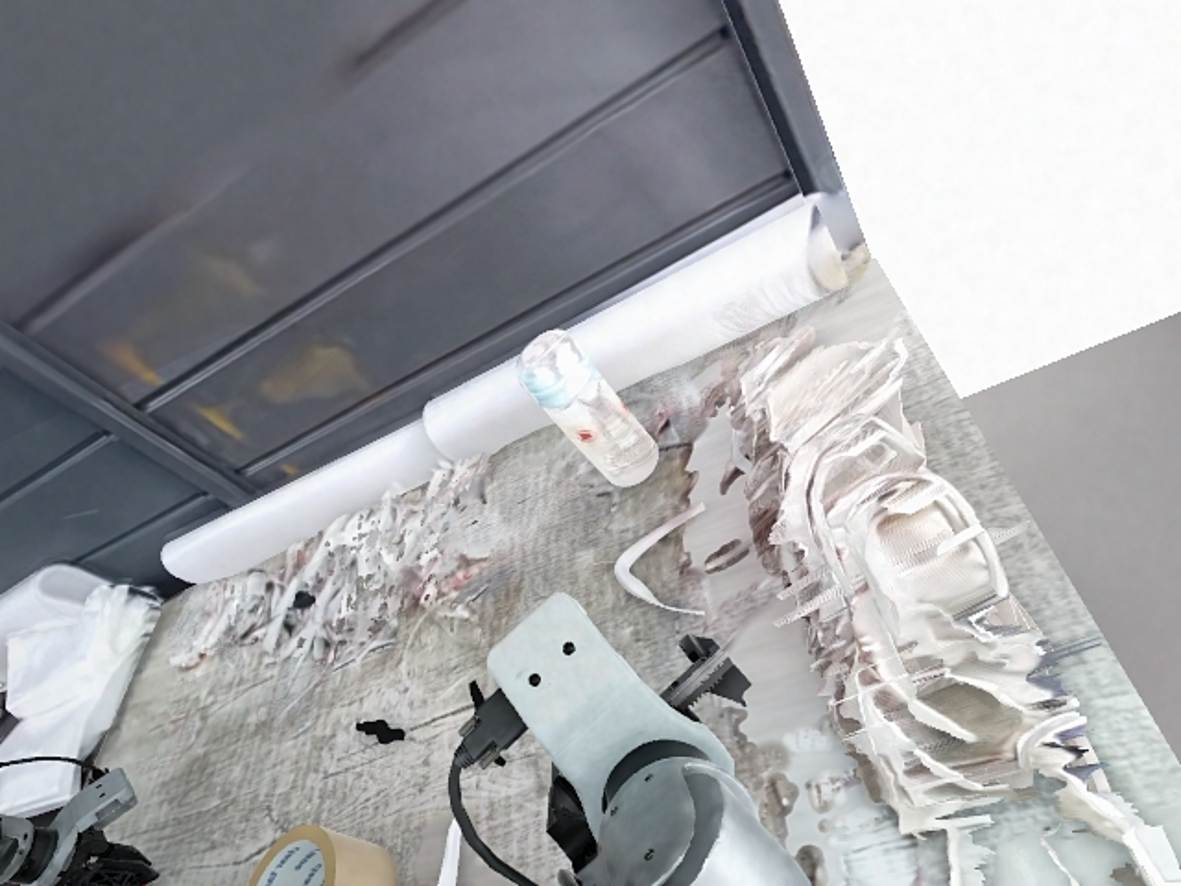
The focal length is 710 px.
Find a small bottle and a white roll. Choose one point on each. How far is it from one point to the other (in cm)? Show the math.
Small bottle: pixel (617, 443), depth ≈ 71.9 cm
White roll: pixel (668, 307), depth ≈ 76.7 cm
Difference in the image plane ≈ 15.8 cm
Depth difference = 76.7 − 71.9 = 4.8 cm
Distance = √(difference in the image plane² + depth difference²) = √(15.8² + 4.8²) = 16.5 cm
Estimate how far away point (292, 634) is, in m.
0.94
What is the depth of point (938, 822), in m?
0.42
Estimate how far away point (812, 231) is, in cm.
71.2
